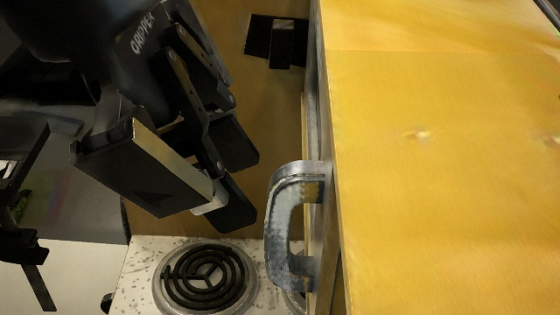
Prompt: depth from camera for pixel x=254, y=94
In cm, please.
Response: 61.2cm

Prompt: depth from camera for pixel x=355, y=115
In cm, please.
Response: 26.8cm

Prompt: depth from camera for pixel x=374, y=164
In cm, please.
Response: 23.9cm

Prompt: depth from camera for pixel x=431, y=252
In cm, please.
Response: 20.1cm

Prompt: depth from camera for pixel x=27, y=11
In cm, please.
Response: 21.0cm

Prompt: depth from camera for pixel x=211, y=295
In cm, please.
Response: 66.6cm

